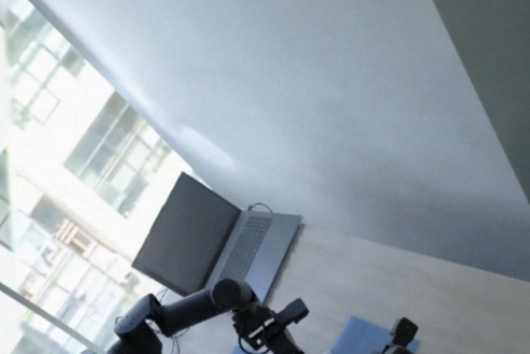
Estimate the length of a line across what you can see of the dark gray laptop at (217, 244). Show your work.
Actual size: about 42.8 cm
Edges: (157, 217), (278, 272)
Size in the image = sqrt((278 - 157)^2 + (272 - 217)^2) = 133 px
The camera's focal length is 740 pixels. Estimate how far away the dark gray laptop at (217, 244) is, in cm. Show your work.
Depth = focal length * actual size / size in the image = 740 * 42.8 / 133 = 238.1 cm
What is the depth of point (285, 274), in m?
2.249
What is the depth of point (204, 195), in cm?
242.7
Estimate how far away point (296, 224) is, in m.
2.317
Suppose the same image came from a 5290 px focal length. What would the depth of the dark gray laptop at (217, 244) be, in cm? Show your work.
Depth = focal length * actual size / size in the image = 5290 * 42.8 / 133 = 1702.3 cm
